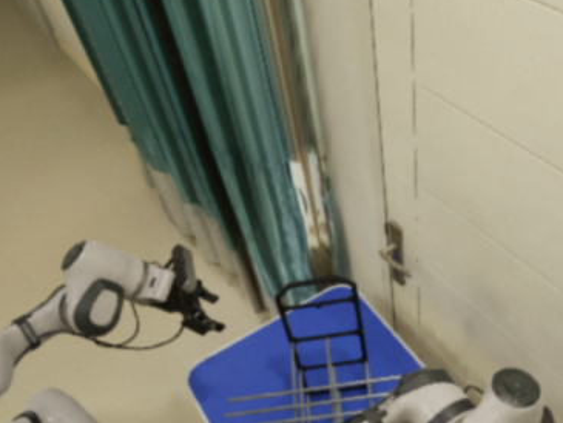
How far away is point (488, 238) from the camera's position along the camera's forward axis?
134.2 centimetres

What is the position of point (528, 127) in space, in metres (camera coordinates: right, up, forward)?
(0.429, 0.144, 1.076)

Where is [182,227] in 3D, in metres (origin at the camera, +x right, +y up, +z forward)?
(-0.486, -0.093, 3.240)

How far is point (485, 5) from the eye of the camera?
103.7 centimetres

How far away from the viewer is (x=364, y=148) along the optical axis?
1635 mm

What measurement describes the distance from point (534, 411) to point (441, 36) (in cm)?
69.2

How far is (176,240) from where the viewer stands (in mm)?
3335

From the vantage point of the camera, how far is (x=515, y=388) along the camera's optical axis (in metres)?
0.818

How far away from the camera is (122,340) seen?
9.583 feet

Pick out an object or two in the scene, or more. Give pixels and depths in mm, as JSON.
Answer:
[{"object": "black rack", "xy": [320, 304], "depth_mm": 1406}]

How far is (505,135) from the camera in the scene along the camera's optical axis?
113.8cm

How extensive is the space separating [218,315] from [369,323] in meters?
1.219

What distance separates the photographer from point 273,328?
1.903 metres
